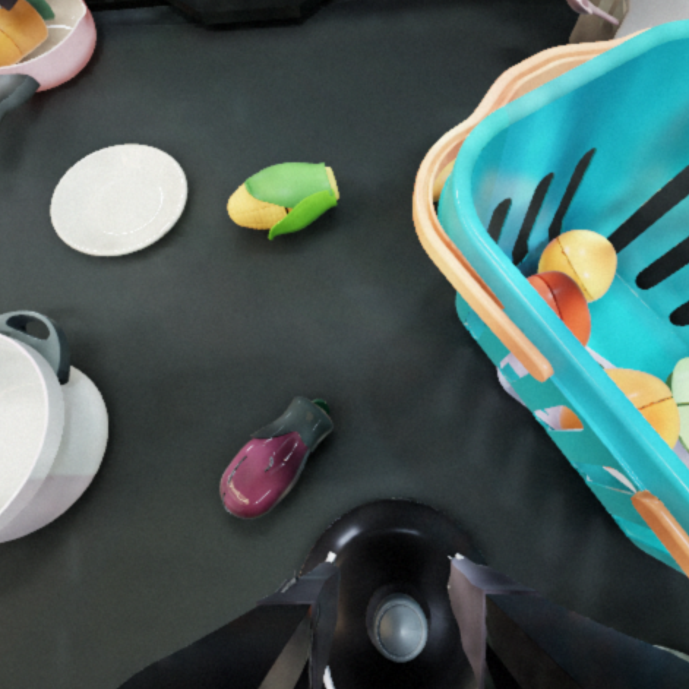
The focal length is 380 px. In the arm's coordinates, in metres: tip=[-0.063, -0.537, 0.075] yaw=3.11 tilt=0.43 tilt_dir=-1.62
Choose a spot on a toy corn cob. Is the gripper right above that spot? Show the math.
Toy corn cob: pixel (293, 192)
Where the gripper would land: (384, 530)
Offset right in the picture ≈ -0.059 m
Offset up in the picture ≈ 0.206 m
Picture right, in the arm's axes = (cos(yaw), sin(yaw)) = (cos(3.11), sin(3.11)) = (-1.000, 0.032)
Picture up, in the arm's axes = (-sin(yaw), cos(yaw)) = (-0.032, -1.000)
Move = offset right · picture right + offset up · picture up = -0.059 · (-1.000, 0.032) + 0.206 · (-0.032, -1.000) = (0.052, -0.208) m
Target = tip + move = (-0.063, -0.537) + (0.052, -0.208) = (-0.011, -0.745) m
Length of the move = √(0.052² + (-0.208)²) = 0.214 m
Lined up (within 0.02 m)? 0.214 ≥ 0.02, so no
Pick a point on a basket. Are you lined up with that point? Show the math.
Basket: pixel (613, 106)
Where the gripper would land: (384, 530)
Offset right in the picture ≈ 0.113 m
Offset up in the picture ≈ 0.203 m
Picture right, in the arm's axes = (cos(yaw), sin(yaw)) = (cos(3.11), sin(3.11)) = (-1.000, 0.032)
Picture up, in the arm's axes = (-sin(yaw), cos(yaw)) = (-0.032, -1.000)
Move = offset right · picture right + offset up · picture up = 0.113 · (-1.000, 0.032) + 0.203 · (-0.032, -1.000) = (-0.119, -0.199) m
Target = tip + move = (-0.063, -0.537) + (-0.119, -0.199) = (-0.182, -0.736) m
Length of the move = √((-0.119)² + (-0.199)²) = 0.232 m
Lined up (within 0.02 m)? 0.232 ≥ 0.02, so no
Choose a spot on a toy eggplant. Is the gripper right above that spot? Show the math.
Toy eggplant: pixel (250, 496)
Where the gripper would land: (384, 530)
Offset right in the picture ≈ -0.071 m
Offset up in the picture ≈ 0.019 m
Picture right, in the arm's axes = (cos(yaw), sin(yaw)) = (cos(3.11), sin(3.11)) = (-1.000, 0.032)
Picture up, in the arm's axes = (-sin(yaw), cos(yaw)) = (-0.032, -1.000)
Move = offset right · picture right + offset up · picture up = -0.071 · (-1.000, 0.032) + 0.019 · (-0.032, -1.000) = (0.070, -0.021) m
Target = tip + move = (-0.063, -0.537) + (0.070, -0.021) = (0.007, -0.558) m
Length of the move = √(0.070² + (-0.021)²) = 0.073 m
Lined up (within 0.02 m)? 0.073 ≥ 0.02, so no
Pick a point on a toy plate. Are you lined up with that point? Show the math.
Toy plate: pixel (89, 217)
Where the gripper would land: (384, 530)
Offset right in the picture ≈ -0.219 m
Offset up in the picture ≈ 0.213 m
Picture right, in the arm's axes = (cos(yaw), sin(yaw)) = (cos(3.11), sin(3.11)) = (-1.000, 0.032)
Picture up, in the arm's axes = (-sin(yaw), cos(yaw)) = (-0.032, -1.000)
Move = offset right · picture right + offset up · picture up = -0.219 · (-1.000, 0.032) + 0.213 · (-0.032, -1.000) = (0.212, -0.220) m
Target = tip + move = (-0.063, -0.537) + (0.212, -0.220) = (0.149, -0.757) m
Length of the move = √(0.212² + (-0.220)²) = 0.306 m
Lined up (within 0.02 m)? 0.306 ≥ 0.02, so no
